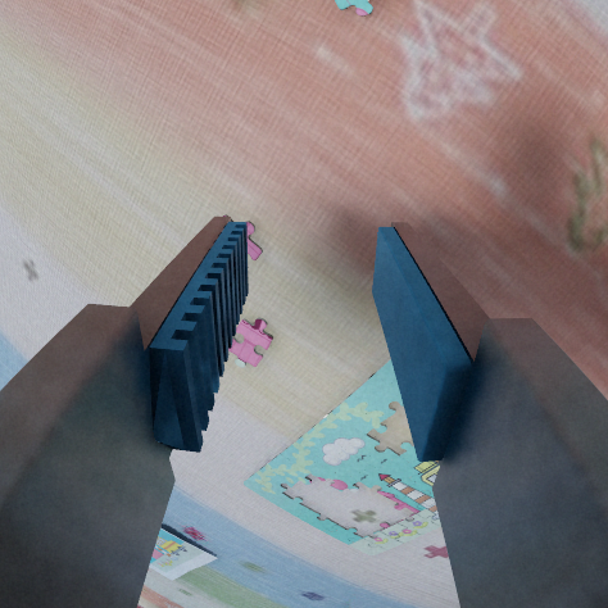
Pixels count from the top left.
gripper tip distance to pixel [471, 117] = 7.2 cm
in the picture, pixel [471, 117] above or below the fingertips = above
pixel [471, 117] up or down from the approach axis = up
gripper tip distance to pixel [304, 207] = 5.7 cm
